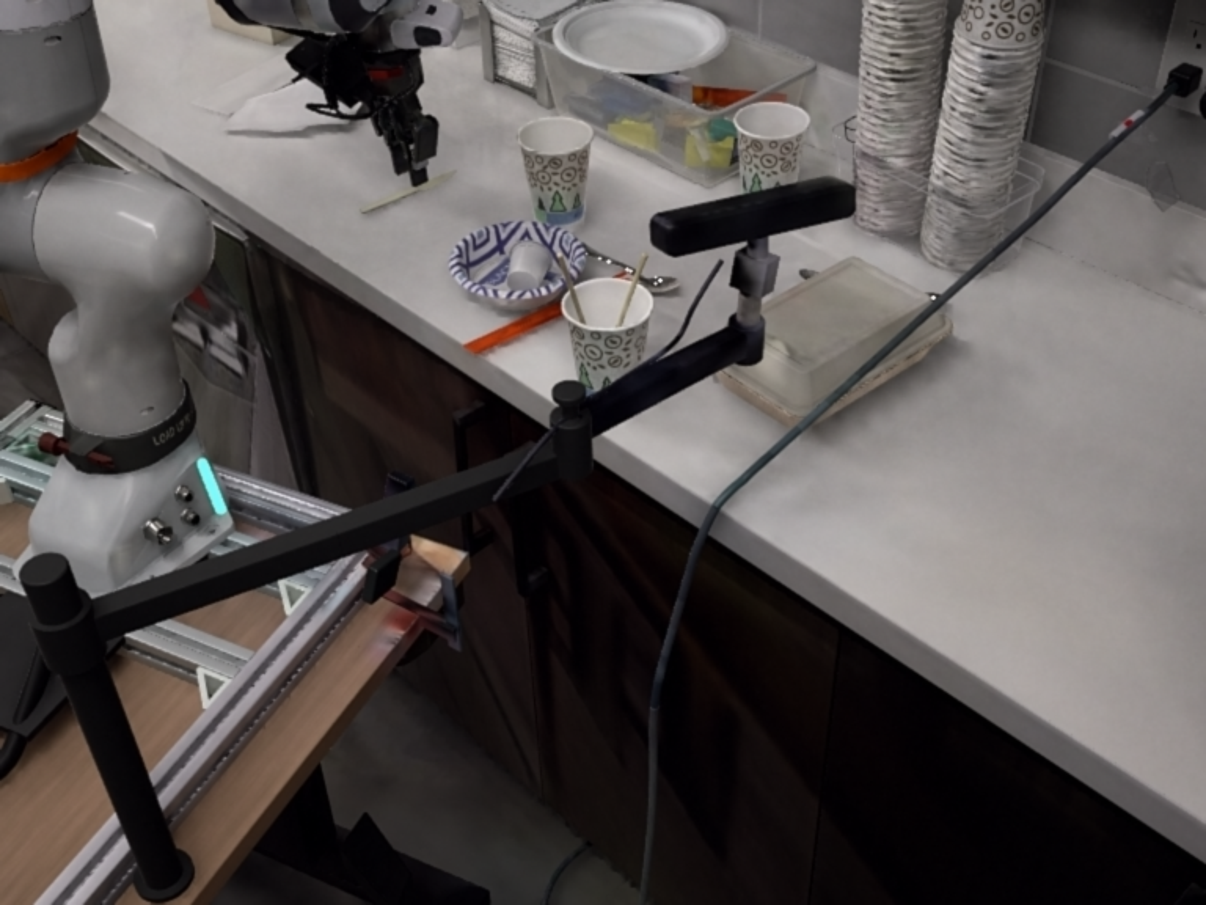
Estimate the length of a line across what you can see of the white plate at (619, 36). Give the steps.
Actual size ≈ 22.6 cm
Edges: (552, 36), (730, 36)
Size in pixels = 730 - 552 = 178 px
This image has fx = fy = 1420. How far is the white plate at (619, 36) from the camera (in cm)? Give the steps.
Depth = focal length * actual size / size in pixels = 1420 * 22.6 / 178 = 180.3 cm
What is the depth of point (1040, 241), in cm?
162.5
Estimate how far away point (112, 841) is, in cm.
115.2
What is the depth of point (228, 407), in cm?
215.1
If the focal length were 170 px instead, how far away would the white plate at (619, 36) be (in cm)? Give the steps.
Depth = focal length * actual size / size in pixels = 170 * 22.6 / 178 = 21.6 cm
